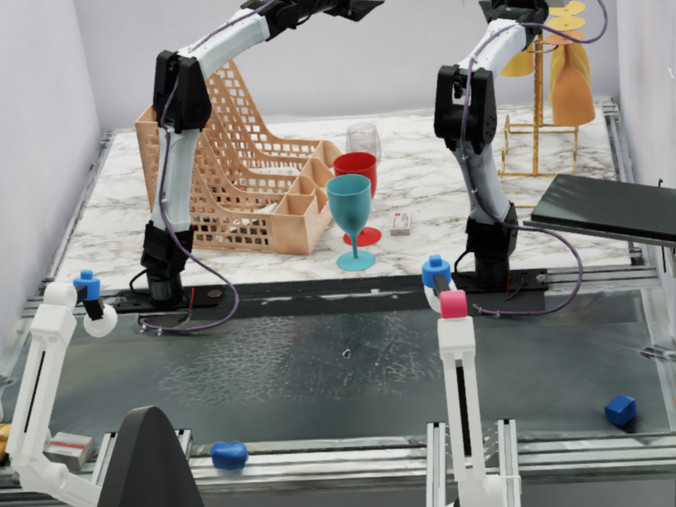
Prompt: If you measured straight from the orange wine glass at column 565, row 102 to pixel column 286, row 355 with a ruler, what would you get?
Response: 0.75 metres

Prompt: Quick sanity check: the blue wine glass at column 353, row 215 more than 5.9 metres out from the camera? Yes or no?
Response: No

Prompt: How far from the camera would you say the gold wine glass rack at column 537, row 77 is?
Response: 3.19 metres

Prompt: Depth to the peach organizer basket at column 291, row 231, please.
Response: 3.18 metres

